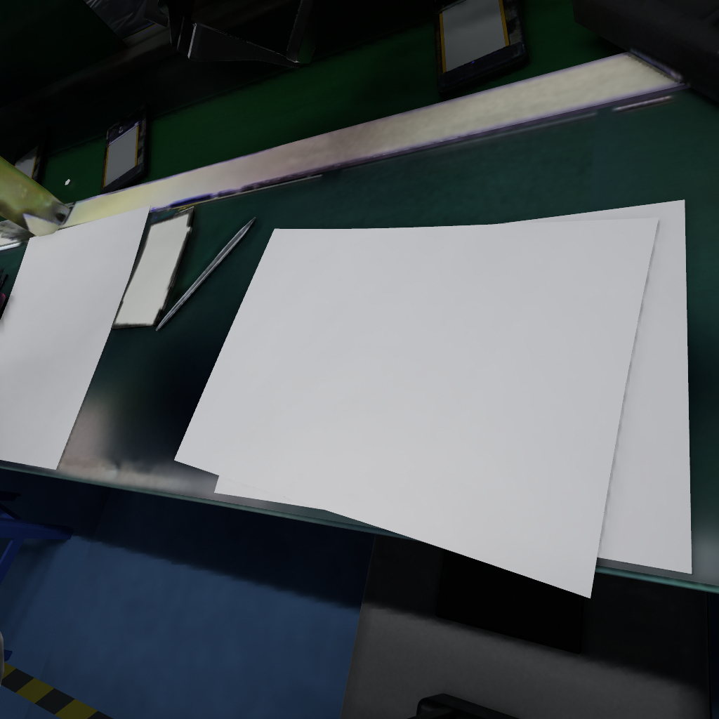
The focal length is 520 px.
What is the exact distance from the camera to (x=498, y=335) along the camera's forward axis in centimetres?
31.7

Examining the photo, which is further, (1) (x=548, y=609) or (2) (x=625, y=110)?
(1) (x=548, y=609)

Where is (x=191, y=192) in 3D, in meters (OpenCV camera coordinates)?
(-0.177, -0.175, 0.552)

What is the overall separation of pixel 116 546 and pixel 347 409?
1325 mm

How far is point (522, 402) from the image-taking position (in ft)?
0.96

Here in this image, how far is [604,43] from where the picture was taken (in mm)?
401

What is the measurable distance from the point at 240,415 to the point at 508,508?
204 mm

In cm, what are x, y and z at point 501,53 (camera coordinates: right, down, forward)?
(11.8, -25.5, 43.7)

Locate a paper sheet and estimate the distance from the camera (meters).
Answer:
[650,479], 0.250 meters

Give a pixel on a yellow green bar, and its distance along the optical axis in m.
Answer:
(21, 203), 0.624 m

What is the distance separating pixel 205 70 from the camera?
27.85 inches

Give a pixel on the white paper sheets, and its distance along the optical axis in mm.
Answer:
(527,330), 309 mm

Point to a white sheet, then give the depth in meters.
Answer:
(59, 280), 0.609 meters

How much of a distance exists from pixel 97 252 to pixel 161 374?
0.23 metres

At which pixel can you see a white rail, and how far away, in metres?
[214,179], 0.542 metres

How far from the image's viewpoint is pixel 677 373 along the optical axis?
0.26 meters

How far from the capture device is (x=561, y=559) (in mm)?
251

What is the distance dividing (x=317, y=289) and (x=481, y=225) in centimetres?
13.0

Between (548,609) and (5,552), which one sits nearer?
(548,609)

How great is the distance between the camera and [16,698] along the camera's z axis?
134.2 cm

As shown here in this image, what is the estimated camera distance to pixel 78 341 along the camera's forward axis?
53.6cm

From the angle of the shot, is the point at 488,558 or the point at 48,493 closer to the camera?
the point at 488,558
